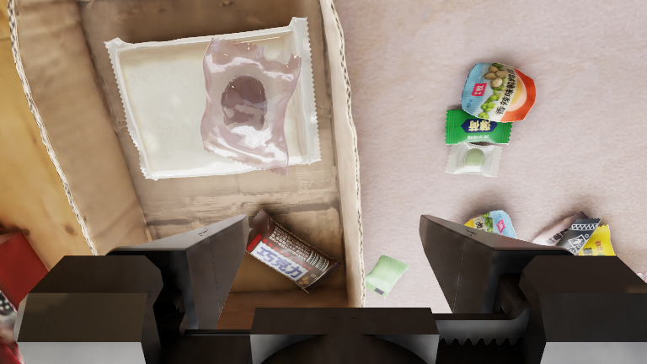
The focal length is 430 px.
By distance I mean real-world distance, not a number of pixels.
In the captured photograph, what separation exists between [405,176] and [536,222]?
0.377 ft

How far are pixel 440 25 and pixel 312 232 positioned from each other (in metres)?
0.18

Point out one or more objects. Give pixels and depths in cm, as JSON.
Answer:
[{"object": "light green candy", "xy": [381, 278], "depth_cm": 36.8}, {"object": "brown chocolate bar", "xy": [265, 241], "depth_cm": 33.0}, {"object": "transparent snack bag", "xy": [251, 120], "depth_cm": 24.7}, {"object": "black candy", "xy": [580, 230], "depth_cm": 33.1}, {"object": "egg snack pack", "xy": [510, 88], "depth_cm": 28.1}]

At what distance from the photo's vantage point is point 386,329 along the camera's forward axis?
0.11 metres

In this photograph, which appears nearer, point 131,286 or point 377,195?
point 131,286

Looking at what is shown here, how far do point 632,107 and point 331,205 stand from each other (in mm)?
227

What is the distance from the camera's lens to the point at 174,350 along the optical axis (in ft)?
0.44

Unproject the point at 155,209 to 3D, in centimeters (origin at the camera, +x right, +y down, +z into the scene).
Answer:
(-13.4, 2.2, 34.1)

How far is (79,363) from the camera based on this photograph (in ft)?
0.39

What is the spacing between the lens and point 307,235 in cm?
34.7

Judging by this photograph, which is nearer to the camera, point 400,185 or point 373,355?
point 373,355

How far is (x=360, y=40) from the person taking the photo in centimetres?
28.6

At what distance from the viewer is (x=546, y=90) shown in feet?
0.98

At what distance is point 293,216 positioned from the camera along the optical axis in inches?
13.38

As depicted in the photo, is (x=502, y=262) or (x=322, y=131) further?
(x=322, y=131)

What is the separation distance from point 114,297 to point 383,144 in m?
0.23

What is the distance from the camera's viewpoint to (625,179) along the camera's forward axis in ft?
1.07

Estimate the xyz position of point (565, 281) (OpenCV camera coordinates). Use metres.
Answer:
(0.070, 0.029, 0.123)
